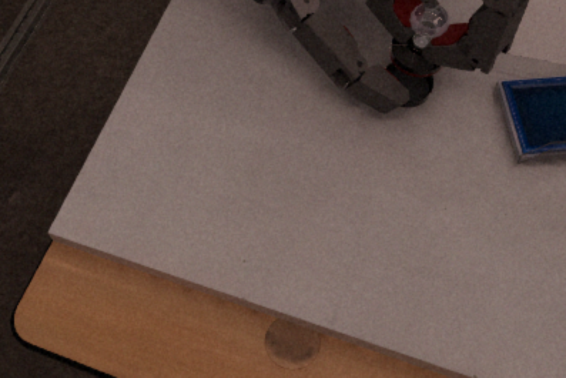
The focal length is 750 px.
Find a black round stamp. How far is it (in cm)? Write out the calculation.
Pixel: (426, 27)
Edge pixels: (413, 76), (424, 2)
Size in the image = sqrt((424 - 413)^2 + (76 - 2)^2) = 75 px
Actual size: about 7.1 cm
Distance from the camera = focal length * actual size / size in the image = 750 * 7.1 / 75 = 71.0 cm
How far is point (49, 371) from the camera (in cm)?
123.8
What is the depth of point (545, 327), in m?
0.61
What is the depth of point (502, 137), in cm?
71.8
